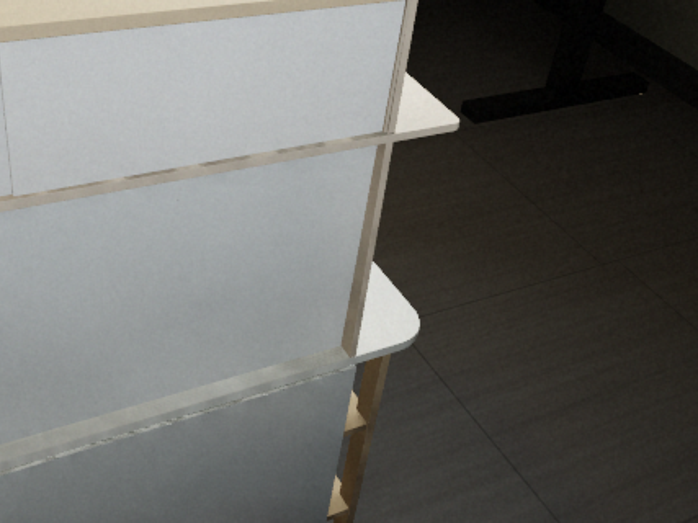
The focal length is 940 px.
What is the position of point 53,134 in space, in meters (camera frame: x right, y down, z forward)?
(-0.208, -0.089, 0.653)

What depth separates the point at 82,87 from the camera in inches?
25.28

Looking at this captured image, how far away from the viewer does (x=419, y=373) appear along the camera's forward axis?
1.763m

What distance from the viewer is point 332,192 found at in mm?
835

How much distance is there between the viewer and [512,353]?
72.49 inches

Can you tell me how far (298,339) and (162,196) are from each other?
0.827ft

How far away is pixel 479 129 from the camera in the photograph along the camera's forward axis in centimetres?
253.3

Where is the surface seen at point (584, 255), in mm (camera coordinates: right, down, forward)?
(535, -13, 2136)

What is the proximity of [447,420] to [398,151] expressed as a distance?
91.1 centimetres

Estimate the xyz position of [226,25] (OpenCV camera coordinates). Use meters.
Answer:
(-0.088, -0.169, 0.670)

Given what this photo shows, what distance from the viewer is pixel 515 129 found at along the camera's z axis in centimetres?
255.9

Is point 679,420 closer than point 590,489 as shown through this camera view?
No

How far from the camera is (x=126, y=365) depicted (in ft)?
2.755

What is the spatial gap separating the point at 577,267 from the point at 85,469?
4.789 feet

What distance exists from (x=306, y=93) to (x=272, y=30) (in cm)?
6.8

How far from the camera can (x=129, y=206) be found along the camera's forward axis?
0.736 meters

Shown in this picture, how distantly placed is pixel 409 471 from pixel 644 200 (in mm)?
1134

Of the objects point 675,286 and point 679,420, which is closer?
point 679,420

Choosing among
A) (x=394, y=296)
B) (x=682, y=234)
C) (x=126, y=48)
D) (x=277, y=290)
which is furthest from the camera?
(x=682, y=234)

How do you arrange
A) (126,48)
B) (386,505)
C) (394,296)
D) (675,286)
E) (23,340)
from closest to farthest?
1. (126,48)
2. (23,340)
3. (394,296)
4. (386,505)
5. (675,286)

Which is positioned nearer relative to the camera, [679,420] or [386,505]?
[386,505]

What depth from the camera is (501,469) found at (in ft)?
5.264

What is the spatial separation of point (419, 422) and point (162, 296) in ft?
3.072
